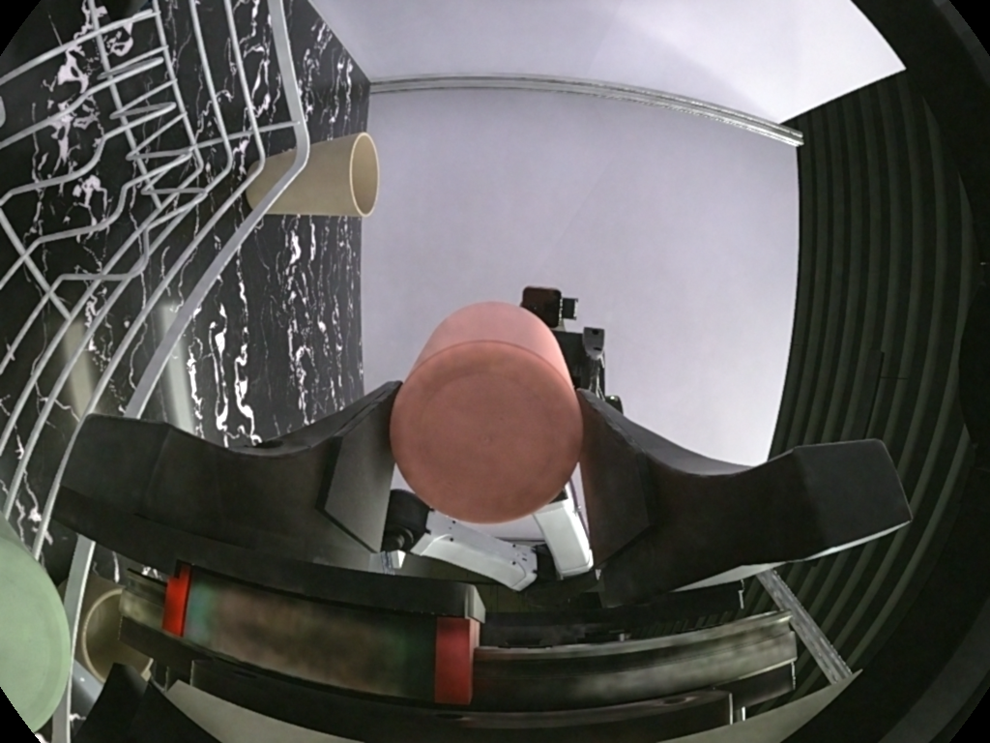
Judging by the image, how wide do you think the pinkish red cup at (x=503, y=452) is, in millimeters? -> 58 millimeters
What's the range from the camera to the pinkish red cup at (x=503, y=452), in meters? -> 0.122 meters
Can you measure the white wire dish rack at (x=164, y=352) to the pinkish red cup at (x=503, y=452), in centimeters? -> 15.8 centimeters
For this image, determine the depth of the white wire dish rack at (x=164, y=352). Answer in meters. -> 0.141 meters
